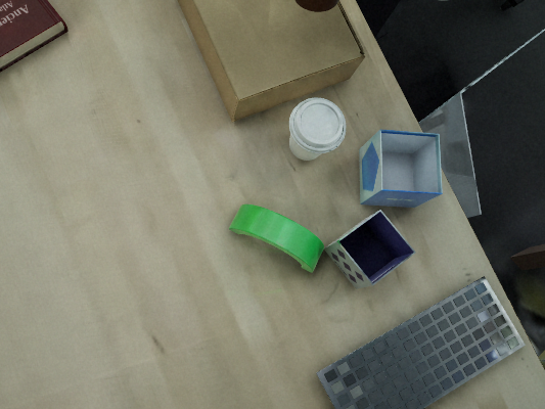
40 cm: is the open box seen at (x=378, y=247) farther than that from the camera? (Y/N)
Y

which is nearer, the green arch block seen at (x=284, y=234) or the grey angular panel seen at (x=454, y=153)
green arch block

Check the photo: how much farther is the spot at pixel (x=429, y=104) than the spot at pixel (x=74, y=60), in centimetres?
109

